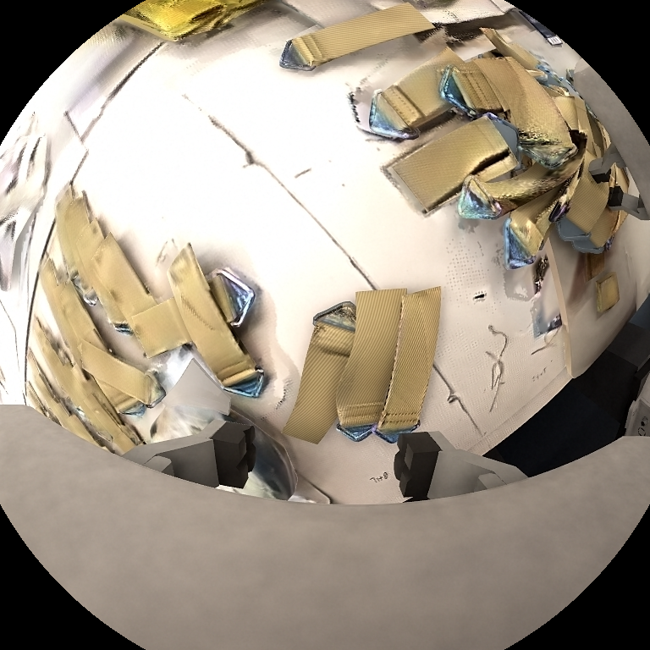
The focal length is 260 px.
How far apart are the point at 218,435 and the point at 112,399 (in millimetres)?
260

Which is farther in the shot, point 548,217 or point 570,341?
point 570,341

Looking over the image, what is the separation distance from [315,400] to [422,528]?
0.586ft

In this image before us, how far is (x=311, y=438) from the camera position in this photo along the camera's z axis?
0.719 feet

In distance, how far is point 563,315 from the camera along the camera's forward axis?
0.560 ft

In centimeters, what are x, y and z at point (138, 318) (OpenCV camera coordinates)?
(-16.5, -0.6, 18.5)

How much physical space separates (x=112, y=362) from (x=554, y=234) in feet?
1.46

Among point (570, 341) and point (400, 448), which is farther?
point (570, 341)

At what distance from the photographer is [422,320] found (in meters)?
0.18

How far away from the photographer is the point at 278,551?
2.2 centimetres

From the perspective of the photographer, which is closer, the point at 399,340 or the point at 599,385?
the point at 399,340

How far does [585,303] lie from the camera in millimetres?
161

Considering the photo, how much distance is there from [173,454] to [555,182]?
247 millimetres

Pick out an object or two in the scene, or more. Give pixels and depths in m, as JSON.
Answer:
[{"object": "tan webbing strap", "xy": [367, 391], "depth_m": 0.195}]

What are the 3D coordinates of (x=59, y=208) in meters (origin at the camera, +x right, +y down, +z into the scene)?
(-0.318, -0.140, 0.163)

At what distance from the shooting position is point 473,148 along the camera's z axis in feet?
0.44

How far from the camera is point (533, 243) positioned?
13.2 centimetres

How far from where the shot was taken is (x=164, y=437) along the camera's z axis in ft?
0.57
